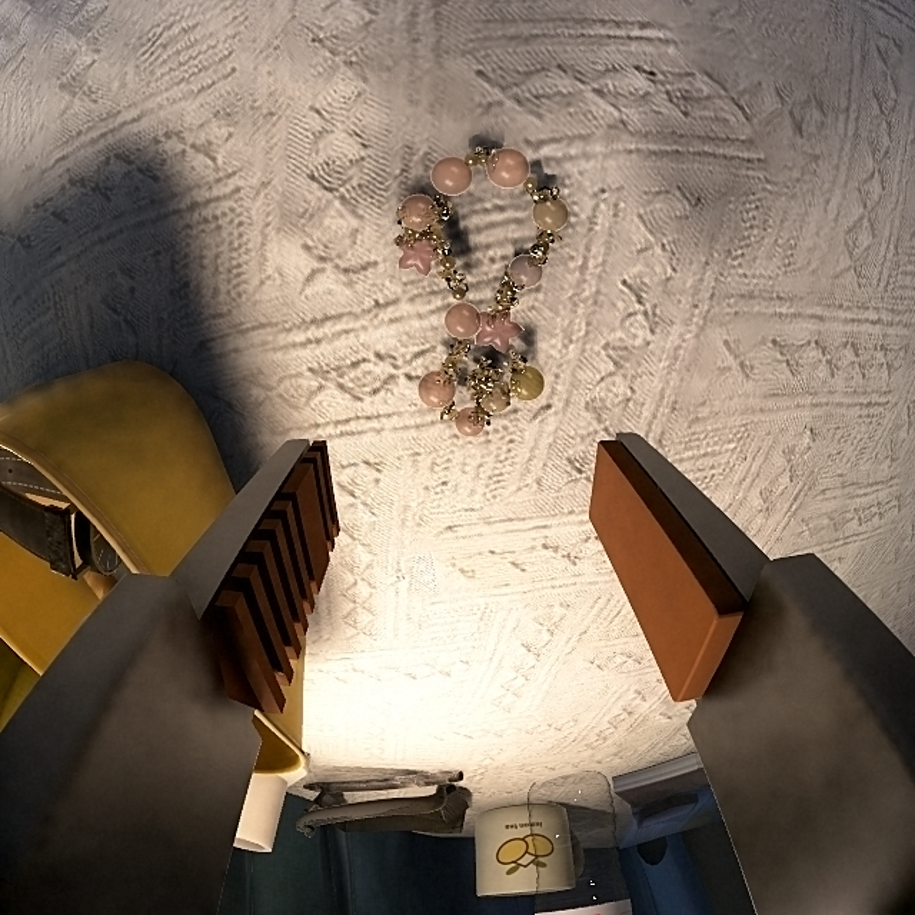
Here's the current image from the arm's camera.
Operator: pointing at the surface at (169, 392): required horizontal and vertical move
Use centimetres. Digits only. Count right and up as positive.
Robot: [-7.6, +0.5]
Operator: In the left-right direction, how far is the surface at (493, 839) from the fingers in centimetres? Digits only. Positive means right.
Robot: +3.2
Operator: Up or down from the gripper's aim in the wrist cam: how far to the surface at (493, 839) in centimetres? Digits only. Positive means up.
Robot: -39.1
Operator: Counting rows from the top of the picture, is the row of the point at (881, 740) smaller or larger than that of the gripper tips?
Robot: larger
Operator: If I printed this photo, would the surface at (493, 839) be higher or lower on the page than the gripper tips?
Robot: lower
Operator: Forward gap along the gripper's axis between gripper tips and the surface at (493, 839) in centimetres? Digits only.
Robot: 7.1
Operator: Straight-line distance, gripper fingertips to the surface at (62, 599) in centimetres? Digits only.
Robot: 18.5
